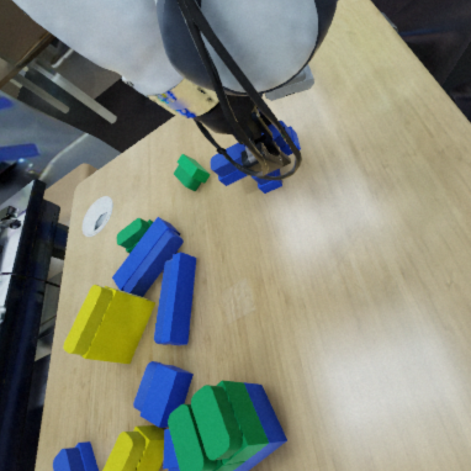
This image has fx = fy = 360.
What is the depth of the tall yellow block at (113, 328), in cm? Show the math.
Actual size ≈ 10.1 cm
Endpoints: (77, 313), (140, 339)
Apparent size = sqrt((140 - 77)^2 + (339 - 313)^2) = 68 px
Depth = focal length * actual size / apparent size = 360 * 10.1 / 68 = 53.5 cm
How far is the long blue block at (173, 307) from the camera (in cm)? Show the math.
Actual size ≈ 12.9 cm
Endpoints: (170, 343), (180, 251)
Apparent size = sqrt((180 - 170)^2 + (343 - 251)^2) = 93 px
Depth = focal length * actual size / apparent size = 360 * 12.9 / 93 = 49.9 cm
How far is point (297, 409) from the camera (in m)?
0.387
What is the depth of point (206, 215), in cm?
59.3
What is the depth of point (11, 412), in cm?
68.1
